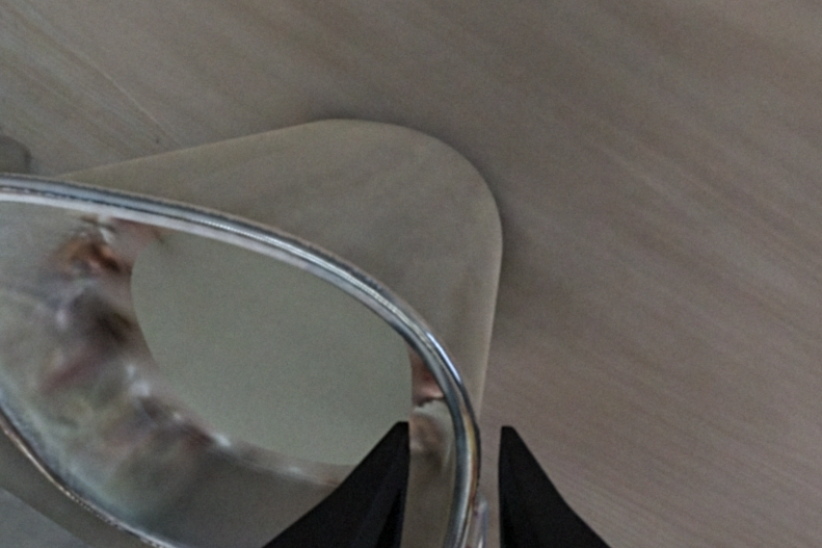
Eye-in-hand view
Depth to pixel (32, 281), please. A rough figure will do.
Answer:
12 centimetres.
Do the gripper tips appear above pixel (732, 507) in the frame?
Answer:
Yes.
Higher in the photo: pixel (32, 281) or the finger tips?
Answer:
Pixel (32, 281).
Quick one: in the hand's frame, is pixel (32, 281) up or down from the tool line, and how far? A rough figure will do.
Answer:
Up 3 centimetres.
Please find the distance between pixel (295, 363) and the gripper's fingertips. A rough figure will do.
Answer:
6 centimetres.
